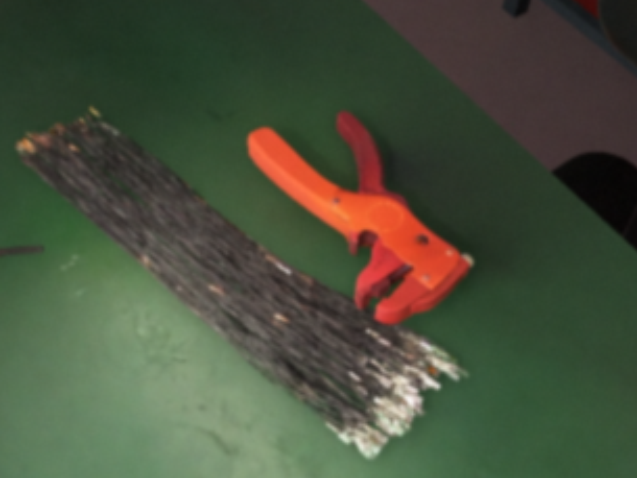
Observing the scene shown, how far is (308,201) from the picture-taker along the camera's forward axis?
57.1 cm

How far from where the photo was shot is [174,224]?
0.57m

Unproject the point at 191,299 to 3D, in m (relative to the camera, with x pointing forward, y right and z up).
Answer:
(0.536, -0.074, -0.035)

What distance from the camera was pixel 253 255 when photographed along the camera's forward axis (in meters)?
0.56

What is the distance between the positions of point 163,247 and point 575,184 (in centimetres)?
77.6

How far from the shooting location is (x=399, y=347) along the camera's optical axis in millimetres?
519

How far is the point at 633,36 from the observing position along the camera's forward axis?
1.506 ft

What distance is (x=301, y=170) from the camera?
576mm

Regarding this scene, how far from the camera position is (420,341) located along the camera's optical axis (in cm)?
52.0

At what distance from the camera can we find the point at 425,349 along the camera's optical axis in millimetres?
518

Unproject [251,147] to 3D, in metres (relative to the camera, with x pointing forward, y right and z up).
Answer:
(0.594, -0.044, 0.062)

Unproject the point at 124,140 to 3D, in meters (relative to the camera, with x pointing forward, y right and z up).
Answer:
(0.611, -0.130, 0.067)

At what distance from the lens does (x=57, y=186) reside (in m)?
0.58
